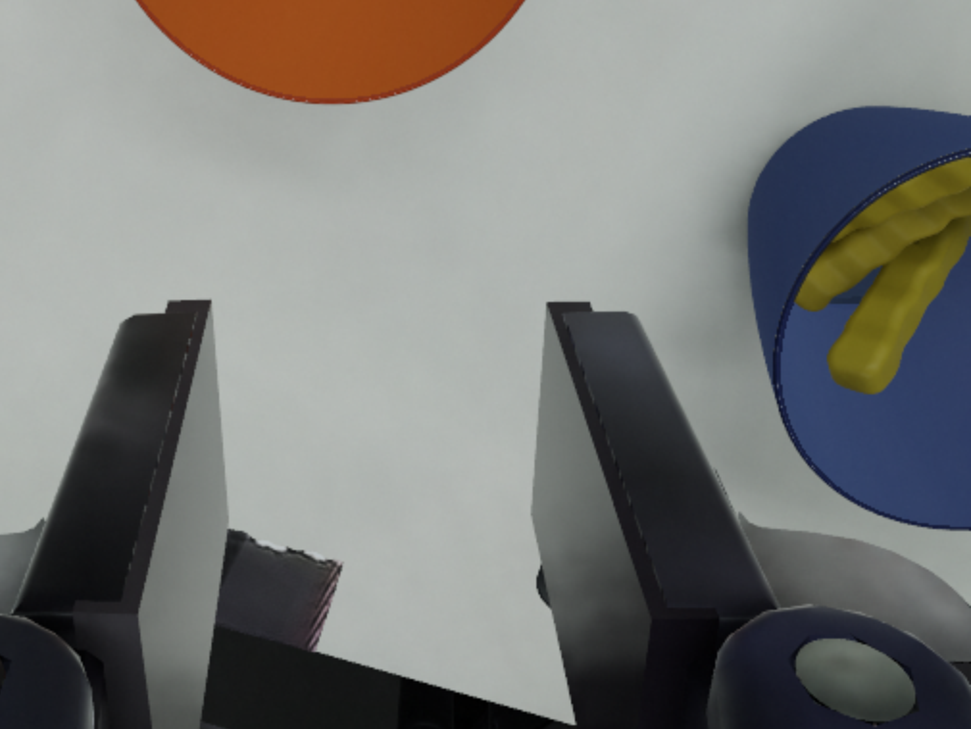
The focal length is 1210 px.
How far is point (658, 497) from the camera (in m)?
0.071
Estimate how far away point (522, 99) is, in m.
0.288
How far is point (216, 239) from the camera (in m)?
0.306
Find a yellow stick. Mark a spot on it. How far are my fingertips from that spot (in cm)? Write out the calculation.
Where the fingertips would meet: pixel (382, 414), depth ≈ 9.9 cm
Yellow stick: pixel (910, 276), depth ≈ 27.0 cm
Forward = object depth - fingertip depth = 27.0 - 9.9 = 17.1 cm
Right of the fingertips ≈ 12.1 cm
Down from the fingertips ≈ -1.2 cm
Distance = sqrt(forward^2 + right^2 + down^2) = sqrt(17.1^2 + 12.1^2 + (-1.2)^2) = 21.0 cm
